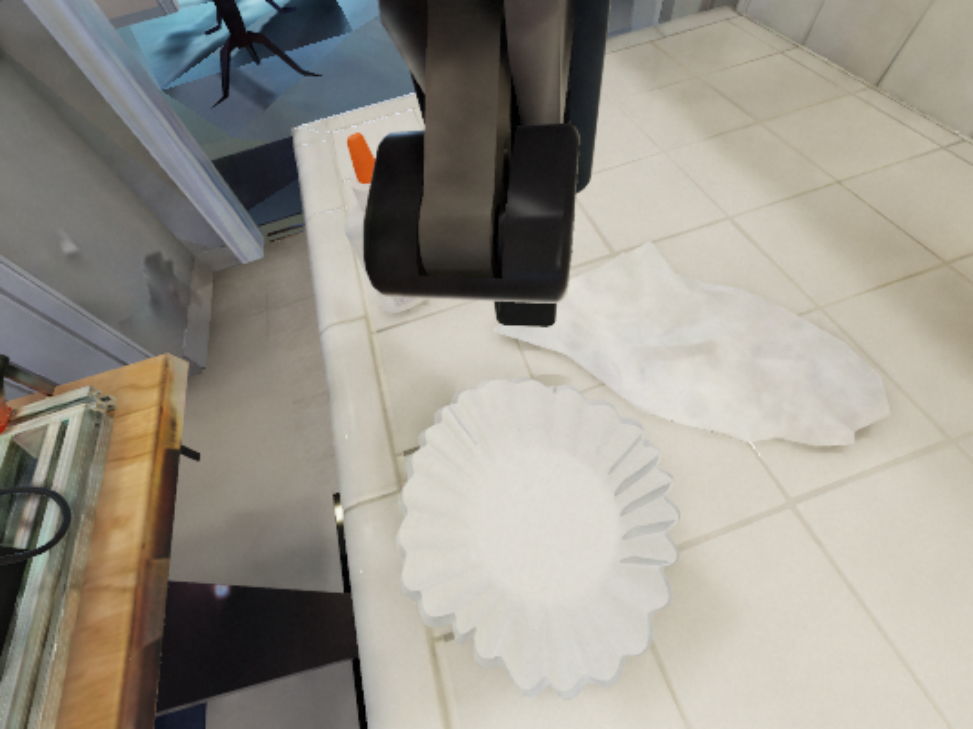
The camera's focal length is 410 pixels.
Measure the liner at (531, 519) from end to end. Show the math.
Actual size ~ 13.5 cm
Endpoints: (425, 438), (649, 610)
Apparent size = sqrt((649 - 425)**2 + (610 - 438)**2) = 282 px
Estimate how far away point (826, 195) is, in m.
0.370
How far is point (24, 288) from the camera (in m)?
0.970
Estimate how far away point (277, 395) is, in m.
1.412
